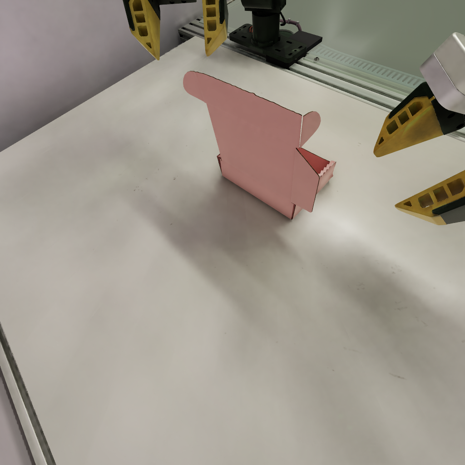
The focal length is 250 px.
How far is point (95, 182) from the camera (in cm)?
48.1
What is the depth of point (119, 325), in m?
0.340
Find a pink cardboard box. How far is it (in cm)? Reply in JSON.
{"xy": [270, 157], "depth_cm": 31.2}
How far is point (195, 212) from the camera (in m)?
0.416
